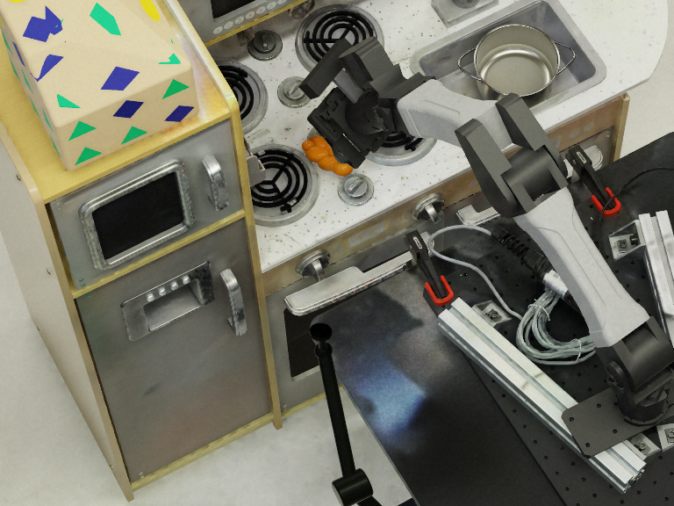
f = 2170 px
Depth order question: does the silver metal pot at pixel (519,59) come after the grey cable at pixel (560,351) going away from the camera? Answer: yes
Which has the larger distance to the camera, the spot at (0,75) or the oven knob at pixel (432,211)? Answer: the oven knob at pixel (432,211)
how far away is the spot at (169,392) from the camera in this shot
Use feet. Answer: roughly 10.8 feet
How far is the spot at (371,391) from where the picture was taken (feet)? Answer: roughly 9.3 feet
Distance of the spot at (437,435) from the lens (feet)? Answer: roughly 9.2 feet
